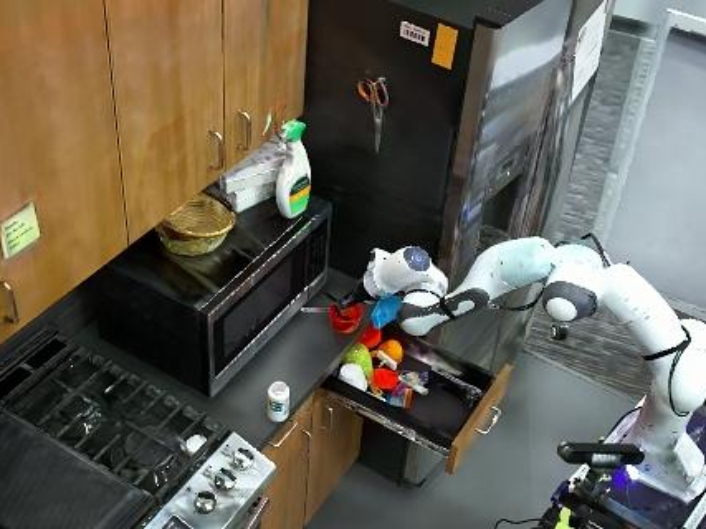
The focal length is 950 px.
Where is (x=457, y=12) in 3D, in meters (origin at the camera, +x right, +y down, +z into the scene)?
(0.241, -0.583, 2.201)

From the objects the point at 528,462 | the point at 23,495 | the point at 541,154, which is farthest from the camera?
the point at 528,462

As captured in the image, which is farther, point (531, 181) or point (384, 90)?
point (531, 181)

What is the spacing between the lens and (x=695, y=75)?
3.223m

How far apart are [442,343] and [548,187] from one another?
54.0cm

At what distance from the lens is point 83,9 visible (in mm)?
1671

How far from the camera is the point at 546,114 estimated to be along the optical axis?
2.597 metres

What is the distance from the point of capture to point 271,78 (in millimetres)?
2326

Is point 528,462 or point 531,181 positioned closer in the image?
point 531,181

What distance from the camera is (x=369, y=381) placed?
266.9 centimetres

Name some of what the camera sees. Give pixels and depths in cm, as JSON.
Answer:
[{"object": "white bottle", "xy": [276, 400], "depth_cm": 233.0}, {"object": "stove grate", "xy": [194, 412], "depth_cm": 227.9}, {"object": "cabinet door", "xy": [182, 76], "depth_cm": 200.5}, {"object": "red measuring cup", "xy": [377, 374], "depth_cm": 262.7}, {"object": "refrigerator", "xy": [503, 106], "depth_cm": 233.8}]

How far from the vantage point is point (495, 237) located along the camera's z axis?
9.246 feet

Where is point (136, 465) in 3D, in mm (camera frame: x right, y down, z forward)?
(-496, 460, 2190)

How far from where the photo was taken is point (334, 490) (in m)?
3.268

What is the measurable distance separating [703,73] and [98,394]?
87.36 inches

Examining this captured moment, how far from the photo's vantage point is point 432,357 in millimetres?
2739

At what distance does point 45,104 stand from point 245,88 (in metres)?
0.640

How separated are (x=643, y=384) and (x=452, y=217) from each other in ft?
5.463
